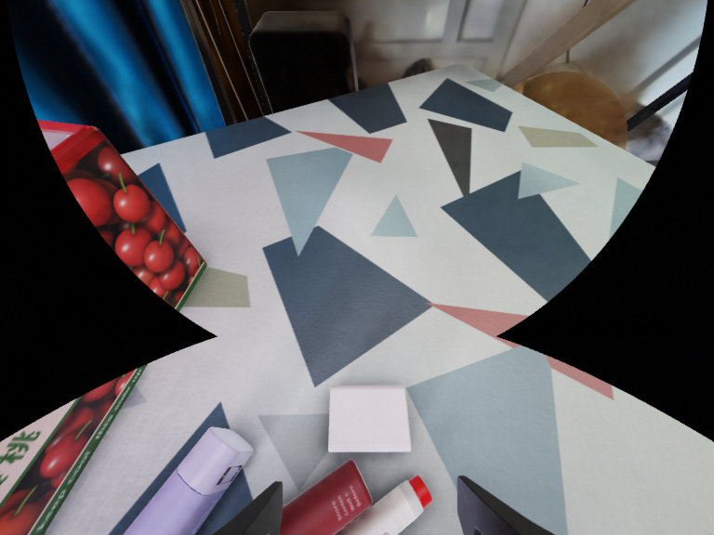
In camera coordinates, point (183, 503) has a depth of 12 cm.
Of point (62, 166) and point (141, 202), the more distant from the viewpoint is point (141, 202).
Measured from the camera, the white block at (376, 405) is 16 cm away.
